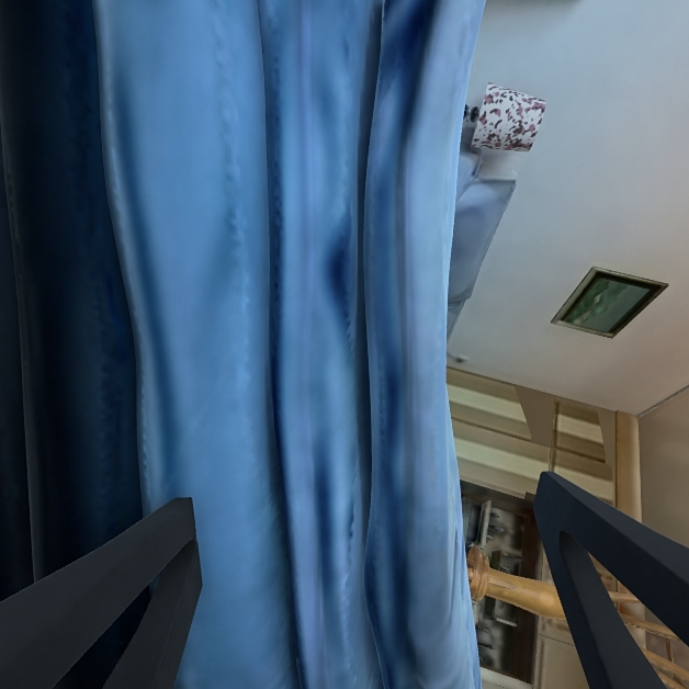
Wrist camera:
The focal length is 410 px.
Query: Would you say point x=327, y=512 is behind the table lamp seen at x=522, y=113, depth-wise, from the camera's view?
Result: No.
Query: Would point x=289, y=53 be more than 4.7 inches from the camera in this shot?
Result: No.
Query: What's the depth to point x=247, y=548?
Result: 0.108 meters.
